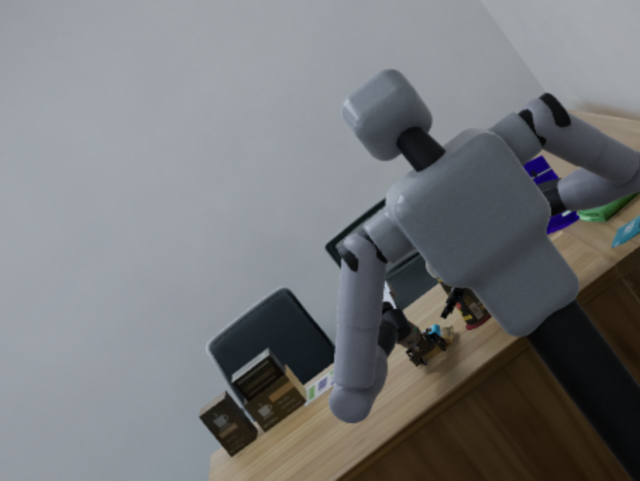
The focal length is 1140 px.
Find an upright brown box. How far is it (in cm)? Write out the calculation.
Position in the image: (227, 429)
Edge pixels: (211, 402), (246, 446)
Span in the image = √((246 − 211)² + (446 − 402)²) = 56 px
True span ≈ 15.8 cm
Depth = focal length × true span ÷ span in the image = 1140 × 15.8 ÷ 56 = 321.6 cm
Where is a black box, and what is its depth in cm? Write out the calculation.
Position in the image: (264, 367)
Edge pixels: (238, 389), (278, 359)
Span in the image = √((278 − 238)² + (389 − 359)²) = 50 px
True span ≈ 13.9 cm
Depth = focal length × true span ÷ span in the image = 1140 × 13.9 ÷ 50 = 316.9 cm
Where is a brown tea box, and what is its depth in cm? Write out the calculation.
Position in the image: (275, 397)
Edge pixels: (253, 417), (298, 380)
Span in the image = √((298 − 253)² + (417 − 380)²) = 58 px
True span ≈ 16.2 cm
Depth = focal length × true span ÷ span in the image = 1140 × 16.2 ÷ 58 = 318.4 cm
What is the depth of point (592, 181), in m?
2.446
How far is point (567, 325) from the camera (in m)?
2.256
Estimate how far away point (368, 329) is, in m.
2.258
